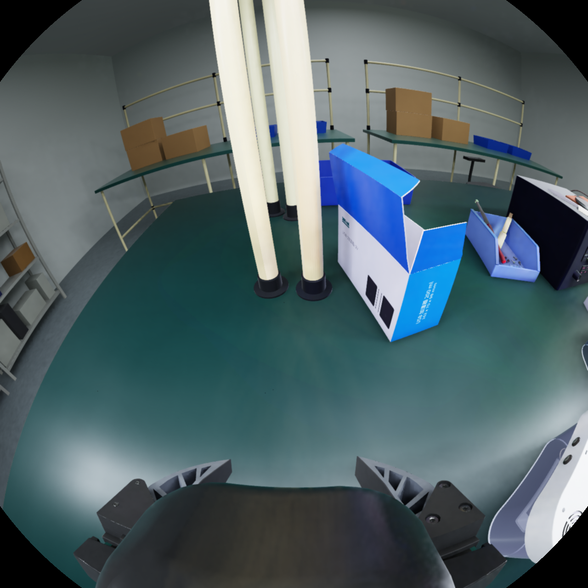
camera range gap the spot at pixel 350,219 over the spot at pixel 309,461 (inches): 4.7
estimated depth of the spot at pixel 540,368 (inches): 7.9
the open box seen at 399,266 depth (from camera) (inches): 8.6
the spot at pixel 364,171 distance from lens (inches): 7.9
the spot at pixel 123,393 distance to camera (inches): 9.5
